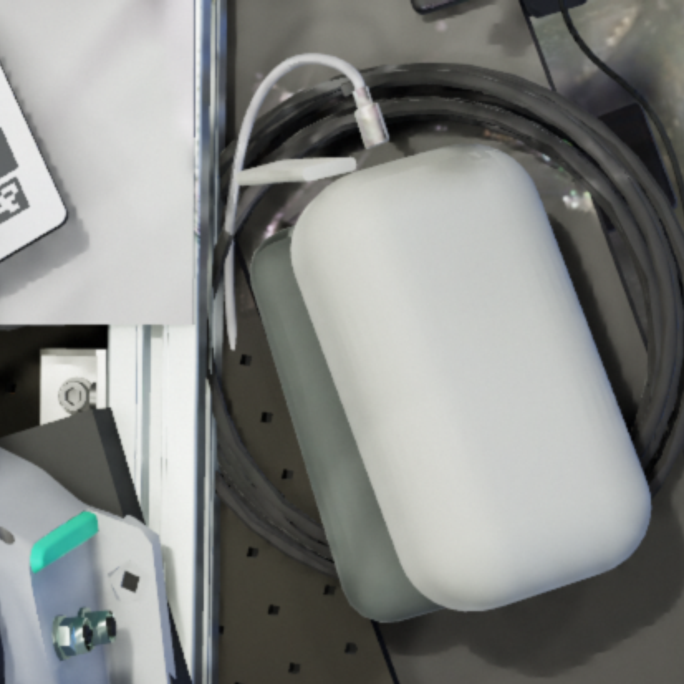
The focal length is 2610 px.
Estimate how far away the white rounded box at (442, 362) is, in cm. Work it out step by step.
Physical size ≈ 17.1 cm
Endpoints: (383, 164), (514, 602)
Size in pixels = √((514 - 383)² + (602 - 164)²) = 457 px
Depth = focal length · physical size / size in pixels = 2610 · 17.1 / 457 = 97.7 cm
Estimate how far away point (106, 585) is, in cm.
103.5
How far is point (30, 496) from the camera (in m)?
1.019
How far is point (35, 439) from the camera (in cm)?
104.8
